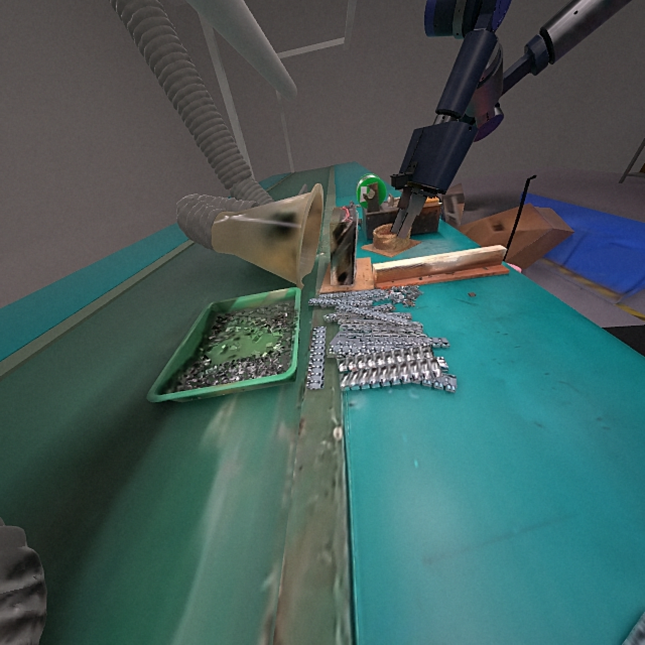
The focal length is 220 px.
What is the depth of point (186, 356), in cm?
30.9
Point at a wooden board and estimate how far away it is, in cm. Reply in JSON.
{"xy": [361, 269], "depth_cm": 45.5}
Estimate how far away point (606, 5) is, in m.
0.424
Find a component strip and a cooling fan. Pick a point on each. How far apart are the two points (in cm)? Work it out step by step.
Component strip: pixel (341, 363), depth ≈ 25.8 cm
Cooling fan: pixel (343, 235), depth ≈ 35.4 cm
Gap in the image plane ≈ 18.8 cm
Depth gap = 35.4 − 25.8 = 9.6 cm
Distance = √(gap in the image plane² + depth gap²) = √(18.8² + 9.6²) = 21.1 cm
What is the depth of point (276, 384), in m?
0.266
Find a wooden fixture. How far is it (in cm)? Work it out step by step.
Pixel: (396, 272)
Opposite edges: (372, 276), (502, 259)
Apparent size = √((502 − 372)² + (276 − 259)²) = 131 px
Actual size ≈ 22.4 cm
Distance = focal length × actual size ÷ apparent size = 220 × 22.4 ÷ 131 = 37.6 cm
